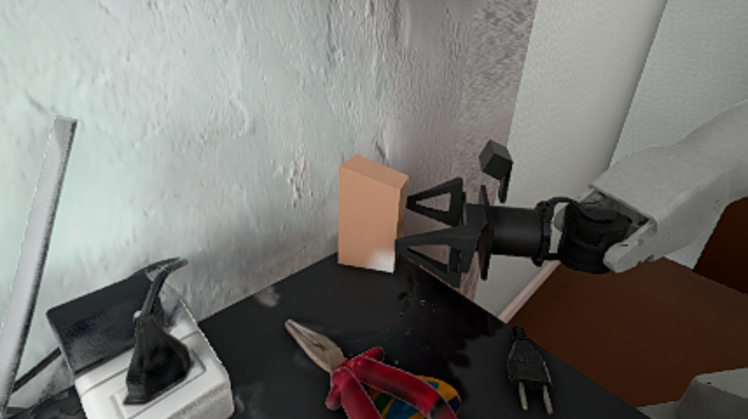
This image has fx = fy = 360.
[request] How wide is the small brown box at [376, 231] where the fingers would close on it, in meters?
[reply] ~0.074 meters
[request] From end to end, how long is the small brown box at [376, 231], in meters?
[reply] ~0.122 meters
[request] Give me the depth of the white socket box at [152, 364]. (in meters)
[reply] ~0.218 meters
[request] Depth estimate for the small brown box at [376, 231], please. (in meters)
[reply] ~0.391 meters
